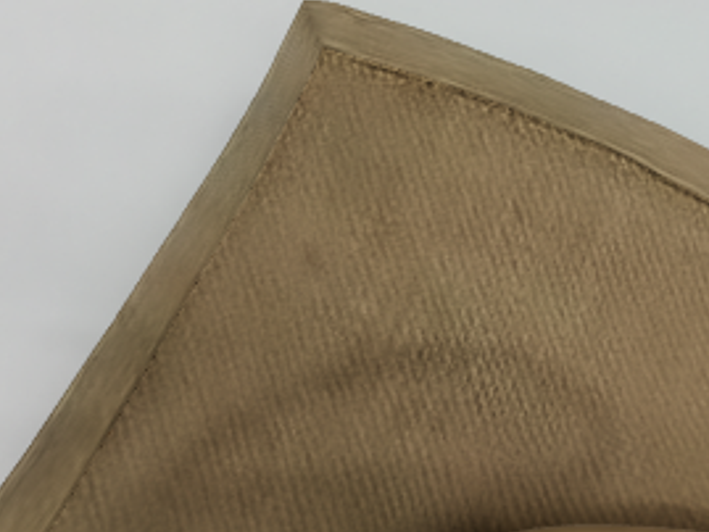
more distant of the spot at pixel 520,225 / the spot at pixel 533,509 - the spot at pixel 520,225
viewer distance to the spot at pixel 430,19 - 26.5 cm
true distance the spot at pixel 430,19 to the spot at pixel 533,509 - 22.2 cm
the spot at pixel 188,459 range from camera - 13.3 cm
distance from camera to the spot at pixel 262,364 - 14.4 cm
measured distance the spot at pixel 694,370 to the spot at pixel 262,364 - 12.6 cm
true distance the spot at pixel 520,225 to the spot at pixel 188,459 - 11.6 cm
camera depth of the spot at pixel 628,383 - 13.8 cm
